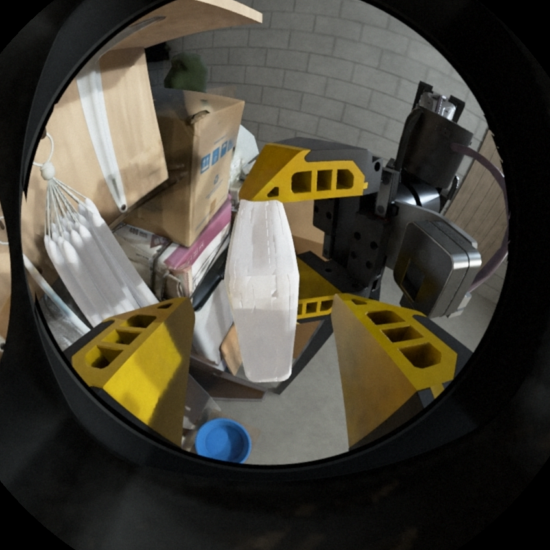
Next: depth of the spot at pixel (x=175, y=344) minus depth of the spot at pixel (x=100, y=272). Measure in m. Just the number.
-0.07
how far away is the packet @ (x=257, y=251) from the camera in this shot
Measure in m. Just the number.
0.08
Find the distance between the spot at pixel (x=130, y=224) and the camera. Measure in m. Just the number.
0.62
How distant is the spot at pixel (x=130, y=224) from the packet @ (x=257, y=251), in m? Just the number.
0.72
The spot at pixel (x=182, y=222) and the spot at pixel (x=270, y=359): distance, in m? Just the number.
0.56
